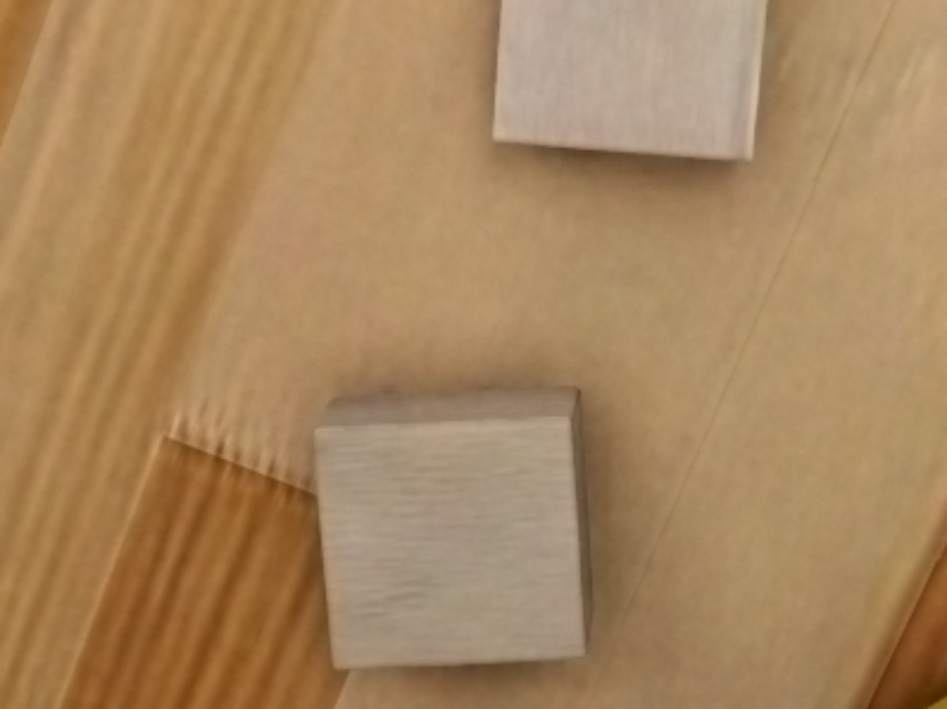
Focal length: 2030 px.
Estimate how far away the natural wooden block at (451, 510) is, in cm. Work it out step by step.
Physical size ≈ 3.2 cm
Endpoints: (446, 392), (459, 666)
Size in the image = √((459 − 446)² + (666 − 392)²) = 274 px
Depth = focal length × physical size ÷ size in the image = 2030 × 3.2 ÷ 274 = 23.7 cm
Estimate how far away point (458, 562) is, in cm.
23.6
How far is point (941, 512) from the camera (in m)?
0.251
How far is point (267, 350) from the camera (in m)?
0.245
